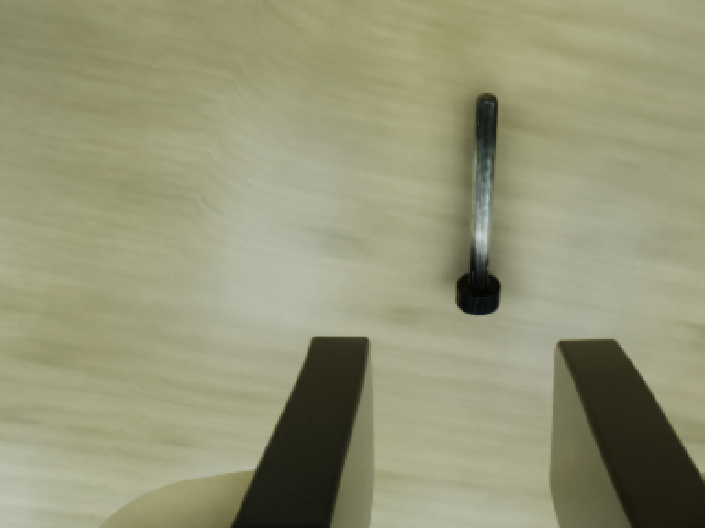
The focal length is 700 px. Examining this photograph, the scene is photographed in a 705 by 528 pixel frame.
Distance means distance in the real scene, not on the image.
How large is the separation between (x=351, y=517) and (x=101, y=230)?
10.8 cm

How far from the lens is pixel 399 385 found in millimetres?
175

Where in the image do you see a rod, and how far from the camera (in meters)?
(485,288), 0.146 meters

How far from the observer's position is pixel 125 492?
0.208 metres

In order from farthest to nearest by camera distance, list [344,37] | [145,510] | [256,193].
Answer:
[256,193], [344,37], [145,510]

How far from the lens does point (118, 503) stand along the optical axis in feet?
0.693

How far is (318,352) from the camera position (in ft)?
0.259

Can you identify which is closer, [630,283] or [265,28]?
[265,28]

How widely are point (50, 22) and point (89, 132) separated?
0.021 m

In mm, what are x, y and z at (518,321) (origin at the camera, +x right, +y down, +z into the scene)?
(39, 13, 160)

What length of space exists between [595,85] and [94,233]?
4.22 inches

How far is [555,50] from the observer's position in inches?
4.79

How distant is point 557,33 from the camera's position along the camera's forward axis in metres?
0.120

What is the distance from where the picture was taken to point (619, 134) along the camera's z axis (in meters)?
0.130

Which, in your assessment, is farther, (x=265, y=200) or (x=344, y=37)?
(x=265, y=200)

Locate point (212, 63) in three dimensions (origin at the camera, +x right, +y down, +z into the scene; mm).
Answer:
(-25, -37, 129)

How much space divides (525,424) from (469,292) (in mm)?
55

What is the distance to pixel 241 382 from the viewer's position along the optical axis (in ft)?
0.585
